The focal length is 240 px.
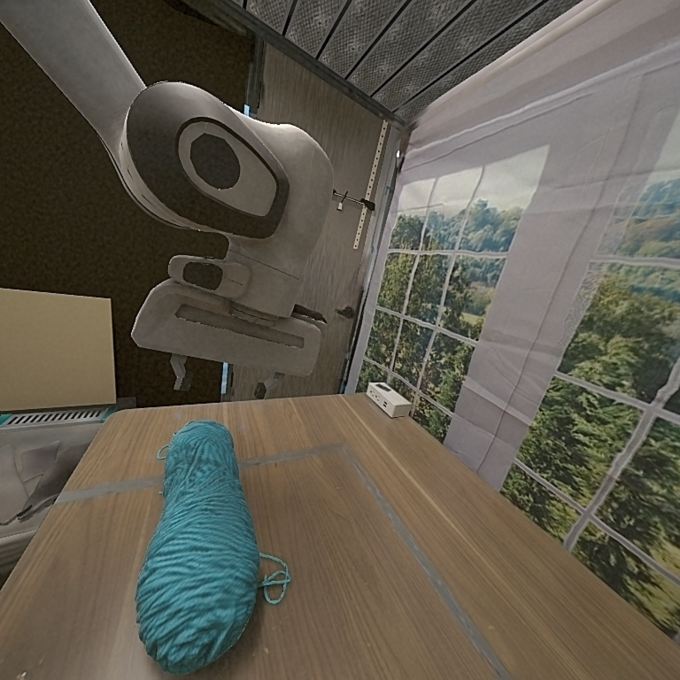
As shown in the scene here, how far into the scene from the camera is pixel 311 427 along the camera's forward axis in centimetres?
59.2

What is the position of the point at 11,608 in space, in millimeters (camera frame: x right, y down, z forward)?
(-325, 265, 232)

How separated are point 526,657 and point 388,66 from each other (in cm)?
220.2

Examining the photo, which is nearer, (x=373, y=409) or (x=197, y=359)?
(x=373, y=409)

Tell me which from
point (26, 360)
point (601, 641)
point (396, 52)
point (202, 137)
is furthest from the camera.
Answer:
point (396, 52)

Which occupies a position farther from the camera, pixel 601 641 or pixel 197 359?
pixel 197 359

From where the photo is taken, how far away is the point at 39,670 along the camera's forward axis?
0.670ft

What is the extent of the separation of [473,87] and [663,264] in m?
0.540

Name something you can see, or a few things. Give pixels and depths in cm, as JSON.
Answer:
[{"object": "white slotted vent", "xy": [48, 422], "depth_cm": 112.4}, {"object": "teal yarn", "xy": [209, 541], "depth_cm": 23.0}, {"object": "white box", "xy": [401, 409], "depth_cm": 71.1}]

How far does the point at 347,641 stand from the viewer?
0.257m

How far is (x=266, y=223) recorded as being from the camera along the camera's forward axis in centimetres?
20.8

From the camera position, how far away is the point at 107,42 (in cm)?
19.2

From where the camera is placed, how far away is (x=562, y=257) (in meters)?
0.424

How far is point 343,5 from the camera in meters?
1.086

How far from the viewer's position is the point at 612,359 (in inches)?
14.64

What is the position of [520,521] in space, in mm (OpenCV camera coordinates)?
(344, 347, 449)

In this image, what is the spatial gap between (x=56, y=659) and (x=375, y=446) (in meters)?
0.497

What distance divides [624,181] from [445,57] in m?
1.495
